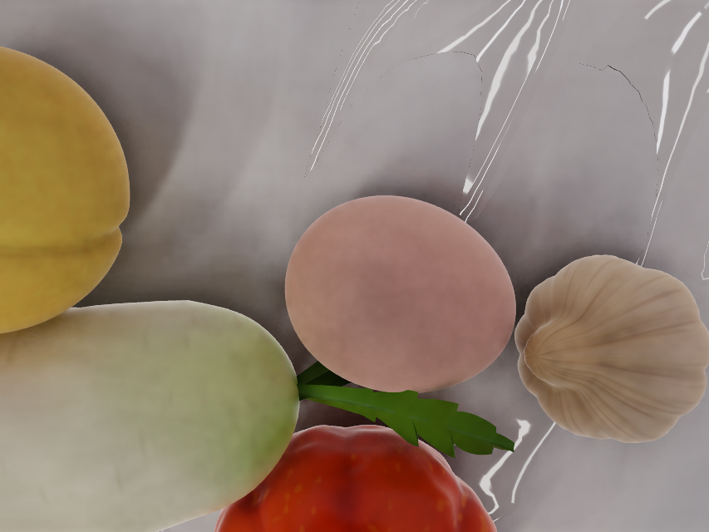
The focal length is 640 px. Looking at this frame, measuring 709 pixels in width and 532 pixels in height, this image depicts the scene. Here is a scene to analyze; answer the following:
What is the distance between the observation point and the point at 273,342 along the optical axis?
15.7 cm

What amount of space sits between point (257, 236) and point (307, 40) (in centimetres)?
5.3

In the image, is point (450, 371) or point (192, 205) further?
point (192, 205)

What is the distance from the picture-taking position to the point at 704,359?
142 millimetres

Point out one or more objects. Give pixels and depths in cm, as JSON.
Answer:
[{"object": "small beige garlic", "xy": [640, 324], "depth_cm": 14.1}, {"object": "pinkish egg", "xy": [396, 294], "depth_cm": 13.0}]

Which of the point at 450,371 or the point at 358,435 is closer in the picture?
the point at 450,371

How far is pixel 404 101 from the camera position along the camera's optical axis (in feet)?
0.535

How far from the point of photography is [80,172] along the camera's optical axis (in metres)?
0.121

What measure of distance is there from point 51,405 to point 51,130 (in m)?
0.055

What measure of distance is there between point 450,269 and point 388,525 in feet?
0.205

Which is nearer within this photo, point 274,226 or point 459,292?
point 459,292

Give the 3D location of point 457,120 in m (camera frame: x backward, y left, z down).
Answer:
(-0.165, -0.027, -0.038)

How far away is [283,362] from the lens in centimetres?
15.4

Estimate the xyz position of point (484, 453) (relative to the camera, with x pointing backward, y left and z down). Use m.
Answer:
(-0.153, -0.031, 0.045)

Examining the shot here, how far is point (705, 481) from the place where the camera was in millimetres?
202

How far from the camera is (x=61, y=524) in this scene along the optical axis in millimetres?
135

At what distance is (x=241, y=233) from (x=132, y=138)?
37mm

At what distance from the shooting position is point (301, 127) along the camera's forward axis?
0.541 ft
